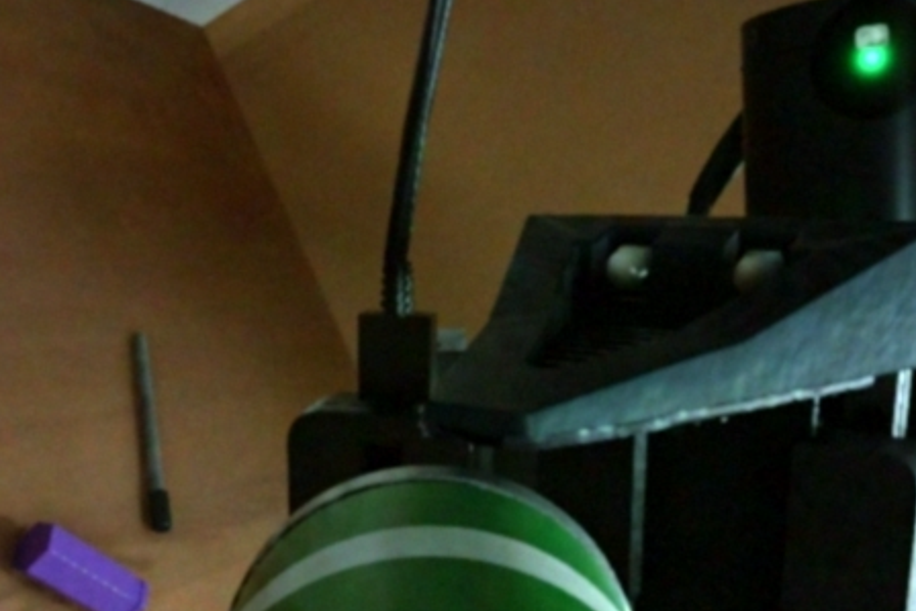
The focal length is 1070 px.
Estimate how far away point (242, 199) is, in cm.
86.8
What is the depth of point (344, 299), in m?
0.927
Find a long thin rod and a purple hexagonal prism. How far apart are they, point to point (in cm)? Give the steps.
Long thin rod: at (156, 497), depth ≈ 60.6 cm
Purple hexagonal prism: at (111, 597), depth ≈ 52.3 cm
Gap across the image ≈ 4.5 cm
Depth gap = 60.6 - 52.3 = 8.3 cm
Total distance = √(gap across the image² + depth gap²) = √(4.5² + 8.3²) = 9.4 cm
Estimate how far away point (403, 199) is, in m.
0.219
